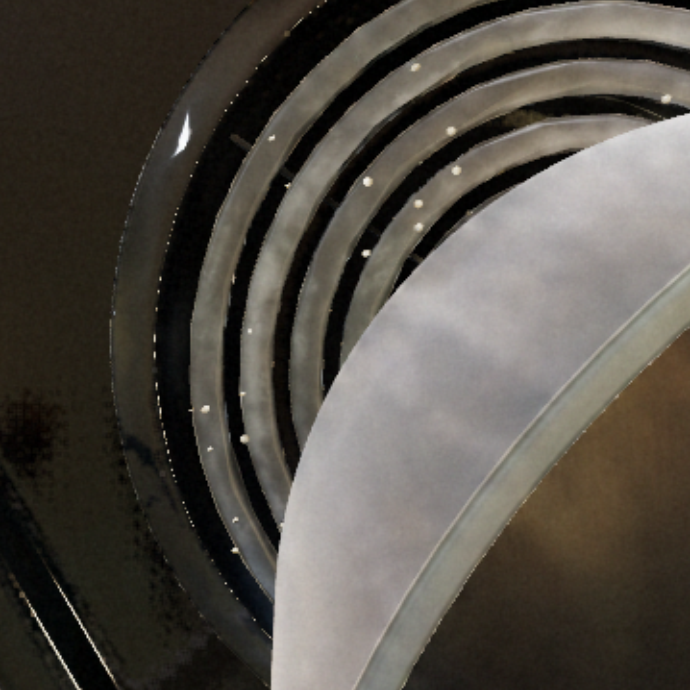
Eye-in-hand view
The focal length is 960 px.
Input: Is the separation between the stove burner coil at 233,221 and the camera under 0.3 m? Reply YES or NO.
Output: YES.
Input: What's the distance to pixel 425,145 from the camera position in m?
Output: About 0.224 m.
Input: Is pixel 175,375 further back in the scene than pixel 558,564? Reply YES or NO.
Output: YES.
